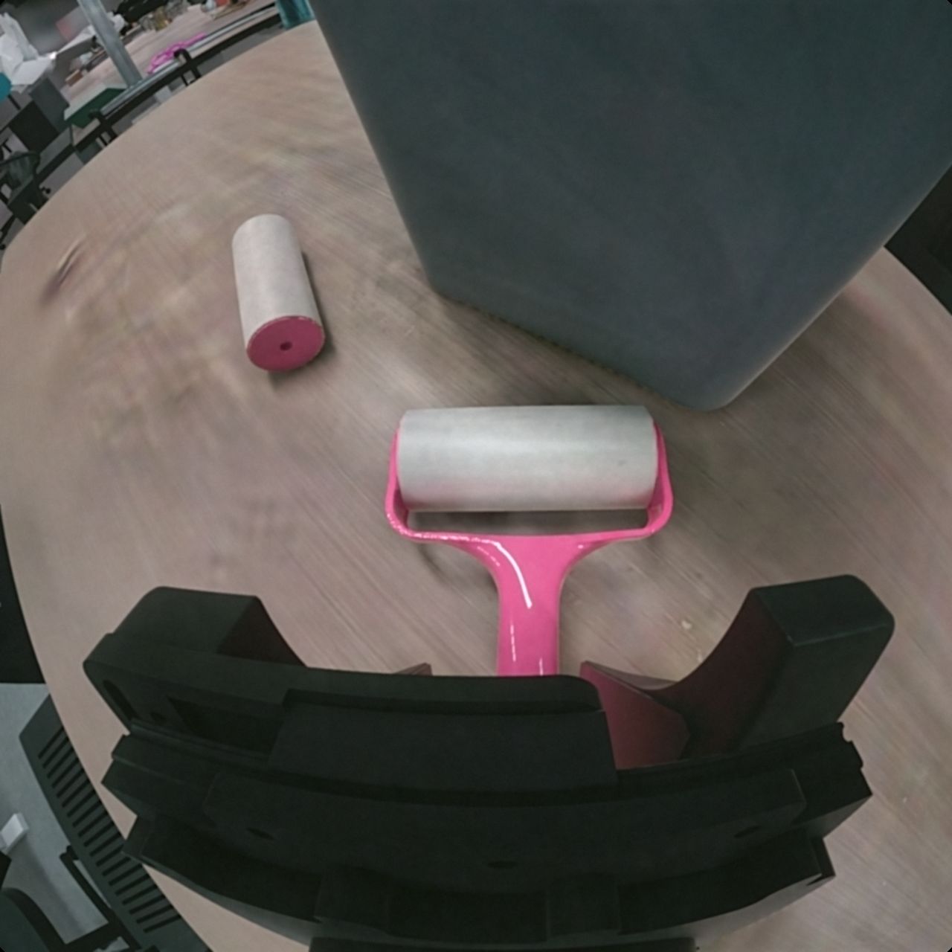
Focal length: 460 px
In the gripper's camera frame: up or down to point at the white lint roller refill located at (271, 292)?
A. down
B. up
B.
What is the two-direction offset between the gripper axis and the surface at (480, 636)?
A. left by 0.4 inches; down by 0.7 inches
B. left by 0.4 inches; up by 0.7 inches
A.
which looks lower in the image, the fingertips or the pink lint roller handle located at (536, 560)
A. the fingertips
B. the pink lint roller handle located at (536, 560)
A.
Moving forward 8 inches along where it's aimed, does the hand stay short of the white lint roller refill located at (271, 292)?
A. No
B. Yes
A.
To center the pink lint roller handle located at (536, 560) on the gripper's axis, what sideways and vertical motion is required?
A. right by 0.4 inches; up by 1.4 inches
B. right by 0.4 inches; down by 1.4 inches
A.
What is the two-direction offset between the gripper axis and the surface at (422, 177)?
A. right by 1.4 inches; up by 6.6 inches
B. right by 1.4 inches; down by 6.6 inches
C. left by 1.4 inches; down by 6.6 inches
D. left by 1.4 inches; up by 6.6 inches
D.
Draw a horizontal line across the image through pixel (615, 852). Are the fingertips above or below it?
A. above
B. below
A.
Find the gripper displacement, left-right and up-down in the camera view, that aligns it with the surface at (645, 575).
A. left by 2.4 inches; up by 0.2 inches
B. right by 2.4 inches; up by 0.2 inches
B.
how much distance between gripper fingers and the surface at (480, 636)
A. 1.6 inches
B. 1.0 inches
A.
